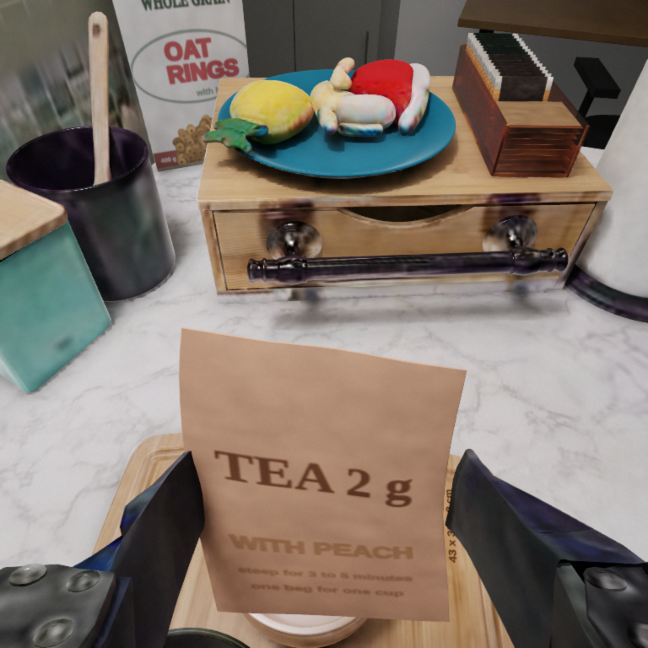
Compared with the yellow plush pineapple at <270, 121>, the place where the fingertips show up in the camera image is lower.
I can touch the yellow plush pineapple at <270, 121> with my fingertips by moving 2 inches left, 8 inches up and 15 inches forward.
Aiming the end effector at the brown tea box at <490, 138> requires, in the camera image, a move up.
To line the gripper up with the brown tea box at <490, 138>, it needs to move 6 inches right.
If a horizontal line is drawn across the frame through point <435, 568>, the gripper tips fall above it.
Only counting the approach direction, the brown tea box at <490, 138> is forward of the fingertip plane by 15 inches.
